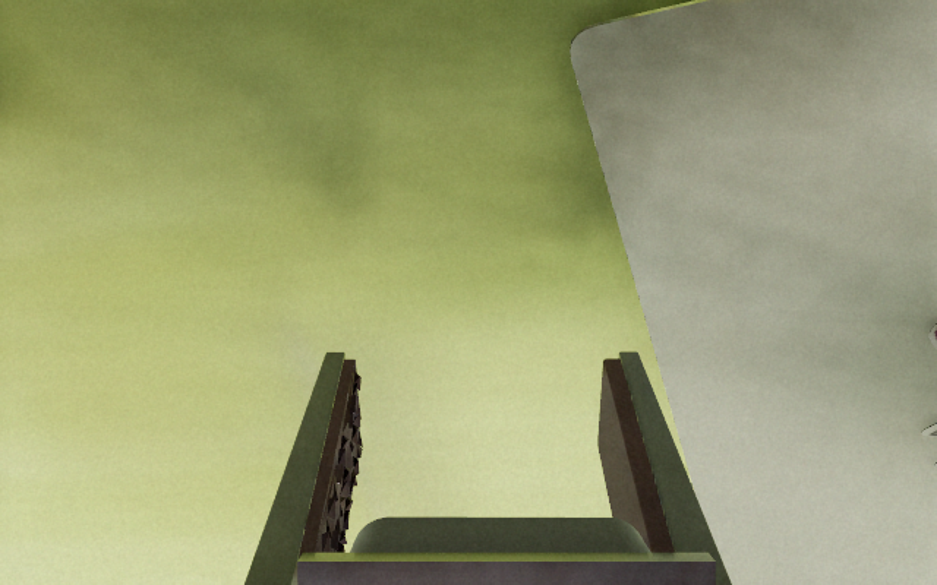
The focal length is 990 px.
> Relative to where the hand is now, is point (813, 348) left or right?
right
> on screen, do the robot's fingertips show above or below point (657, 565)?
above
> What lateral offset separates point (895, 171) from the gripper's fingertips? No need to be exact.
0.08 meters to the right
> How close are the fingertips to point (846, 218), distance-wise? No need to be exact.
0.09 meters
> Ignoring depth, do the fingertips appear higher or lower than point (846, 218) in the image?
lower
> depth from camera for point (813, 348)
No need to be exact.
0.24 meters
